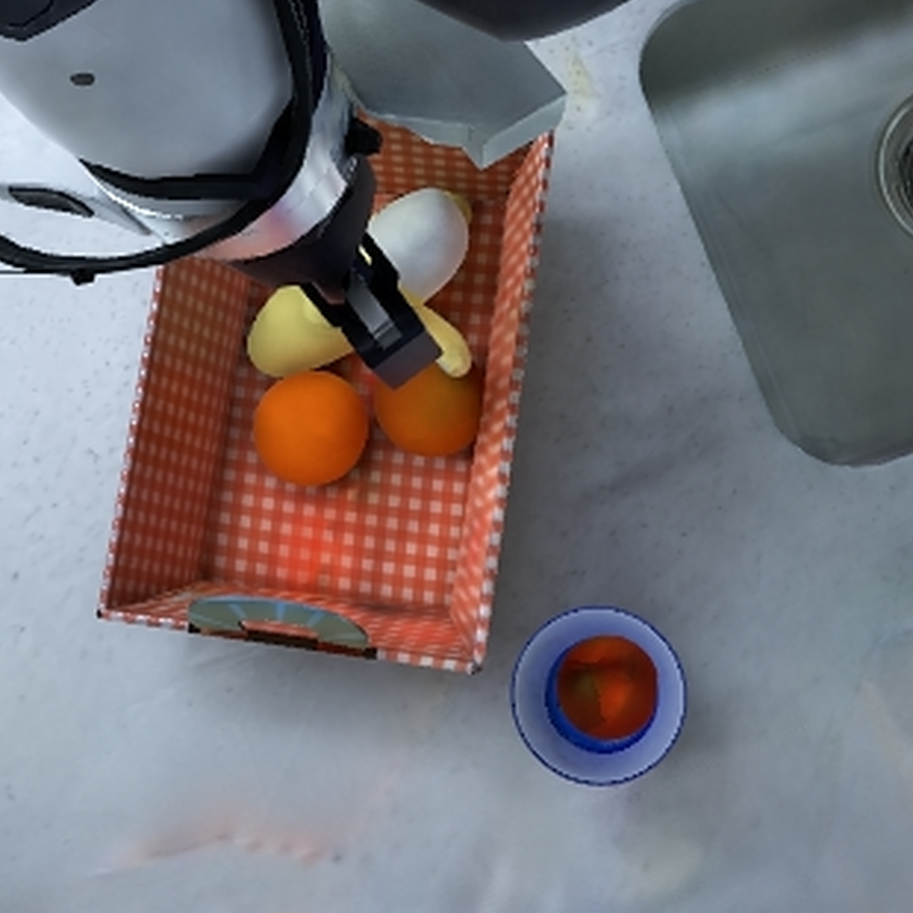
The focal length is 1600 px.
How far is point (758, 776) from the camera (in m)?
0.76
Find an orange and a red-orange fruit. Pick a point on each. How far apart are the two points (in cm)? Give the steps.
Orange: pixel (316, 407), depth ≈ 78.3 cm
Red-orange fruit: pixel (596, 670), depth ≈ 72.0 cm
Offset in the image plane ≈ 17.3 cm
Depth offset = 78.3 - 72.0 = 6.3 cm
Straight-line distance = sqrt(offset in the image plane^2 + depth offset^2) = sqrt(17.3^2 + 6.3^2) = 18.4 cm
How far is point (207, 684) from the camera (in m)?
0.80
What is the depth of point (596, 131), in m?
0.84
